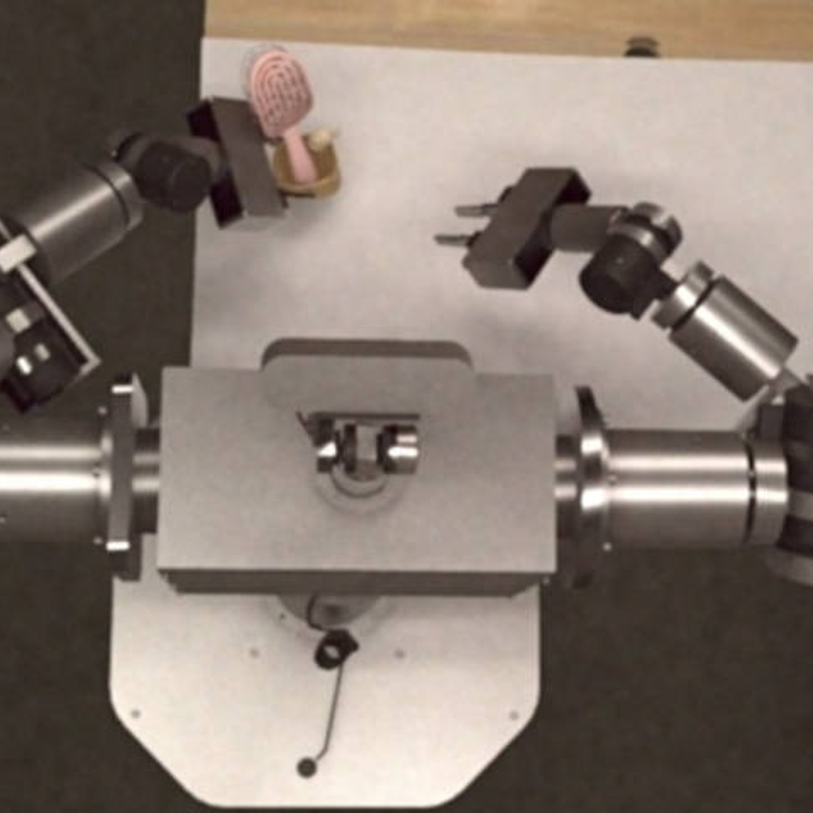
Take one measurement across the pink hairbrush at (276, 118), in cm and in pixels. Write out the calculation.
Actual size ≈ 7.0 cm
Edge pixels: (256, 125), (313, 106)
Size in the image = √((313 - 256)² + (125 - 106)²) = 60 px
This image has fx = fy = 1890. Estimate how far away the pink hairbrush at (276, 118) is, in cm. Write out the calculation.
Distance = focal length × actual size / size in the image = 1890 × 7.0 / 60 = 220.5 cm
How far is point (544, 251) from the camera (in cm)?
203.7
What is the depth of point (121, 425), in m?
1.521
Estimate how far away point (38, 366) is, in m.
1.818
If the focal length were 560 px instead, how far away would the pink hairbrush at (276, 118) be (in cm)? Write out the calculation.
Distance = focal length × actual size / size in the image = 560 × 7.0 / 60 = 65.3 cm
